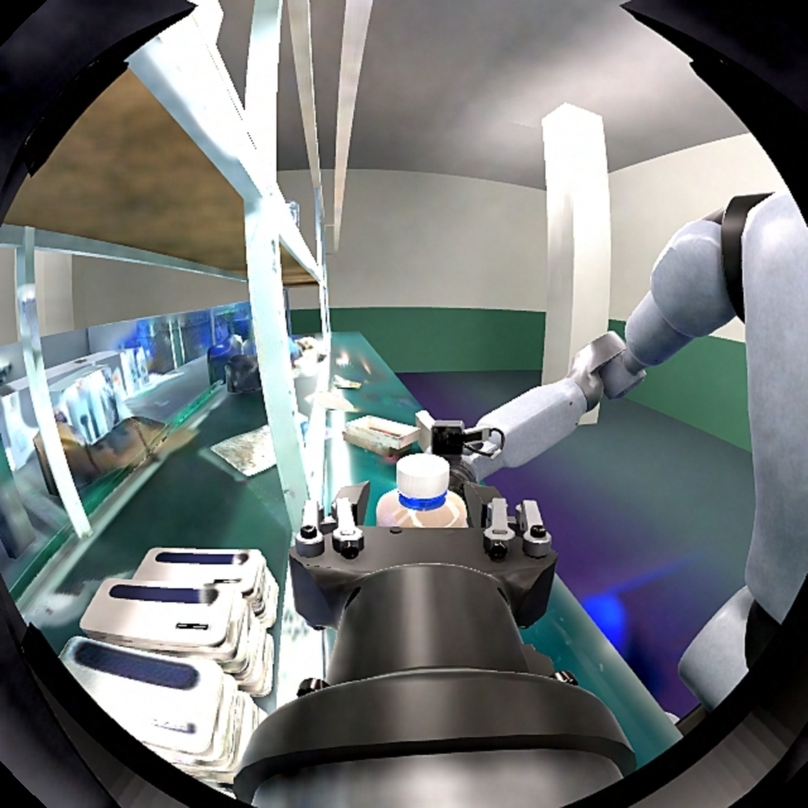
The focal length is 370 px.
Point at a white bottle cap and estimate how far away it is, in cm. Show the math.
Pixel: (419, 471)
Edge pixels: (396, 475), (449, 475)
Size in pixels = 449 - 396 = 53 px
True size ≈ 3.5 cm
Distance = focal length * true size / size in pixels = 370 * 3.5 / 53 = 24.4 cm
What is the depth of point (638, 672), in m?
0.850
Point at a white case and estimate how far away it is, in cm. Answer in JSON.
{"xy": [150, 617], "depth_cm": 24.4}
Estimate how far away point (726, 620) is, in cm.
22.0
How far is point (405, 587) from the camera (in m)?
0.079
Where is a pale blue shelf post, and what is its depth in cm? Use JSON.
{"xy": [274, 379], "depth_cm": 46.1}
